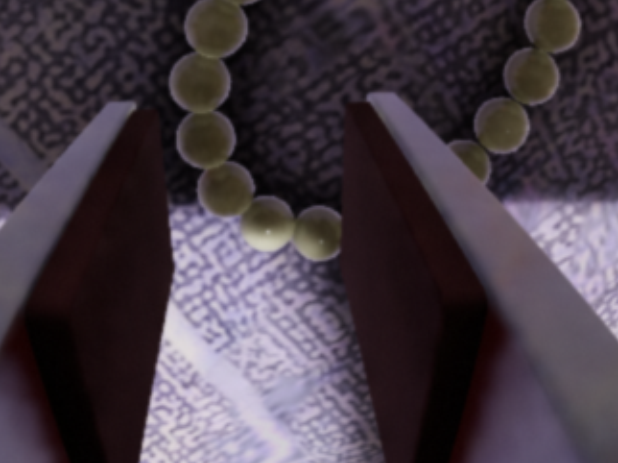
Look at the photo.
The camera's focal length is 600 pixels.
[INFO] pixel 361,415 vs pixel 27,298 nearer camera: pixel 27,298
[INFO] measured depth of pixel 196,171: 10.4 cm
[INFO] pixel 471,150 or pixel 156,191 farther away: pixel 471,150
